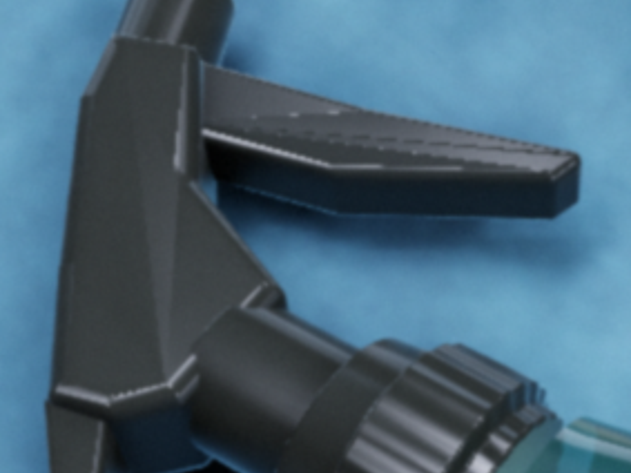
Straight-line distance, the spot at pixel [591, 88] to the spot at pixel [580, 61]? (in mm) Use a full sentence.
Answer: Measured point to point, the spot at pixel [591, 88] and the spot at pixel [580, 61] are 5 mm apart.
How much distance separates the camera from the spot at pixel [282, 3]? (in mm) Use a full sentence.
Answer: The range from the camera to the spot at pixel [282, 3] is 220 mm.
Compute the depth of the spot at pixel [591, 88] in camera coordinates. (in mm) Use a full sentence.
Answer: The spot at pixel [591, 88] appears at a camera distance of 213 mm.
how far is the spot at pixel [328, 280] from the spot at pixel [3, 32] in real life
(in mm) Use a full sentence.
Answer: The distance separating the spot at pixel [3, 32] and the spot at pixel [328, 280] is roughly 61 mm.
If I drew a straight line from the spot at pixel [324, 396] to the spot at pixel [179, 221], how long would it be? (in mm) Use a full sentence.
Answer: The real-world distance between the spot at pixel [324, 396] and the spot at pixel [179, 221] is approximately 32 mm.
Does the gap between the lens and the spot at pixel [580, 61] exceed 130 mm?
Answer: yes
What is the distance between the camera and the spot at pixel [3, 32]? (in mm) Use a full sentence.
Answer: Along the camera's viewing axis, the spot at pixel [3, 32] is 216 mm out.
